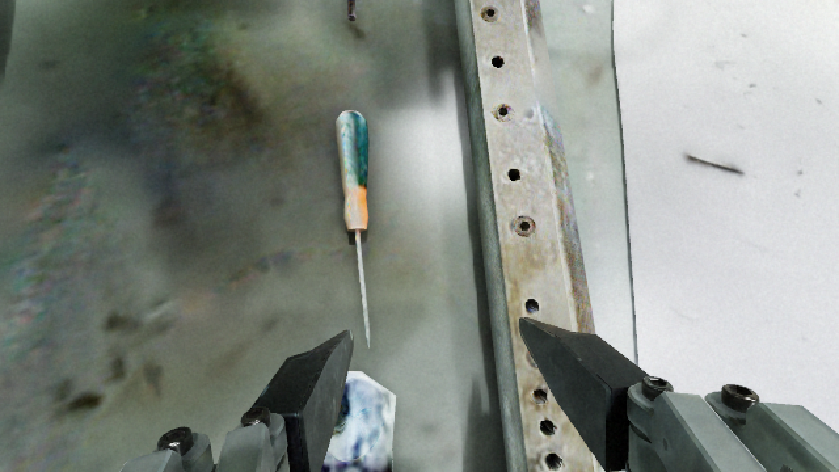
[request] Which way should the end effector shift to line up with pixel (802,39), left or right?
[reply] right
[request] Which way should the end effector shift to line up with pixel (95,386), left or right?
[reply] left
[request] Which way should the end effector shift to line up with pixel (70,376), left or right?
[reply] left
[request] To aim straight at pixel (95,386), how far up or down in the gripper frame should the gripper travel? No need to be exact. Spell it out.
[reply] down by five centimetres
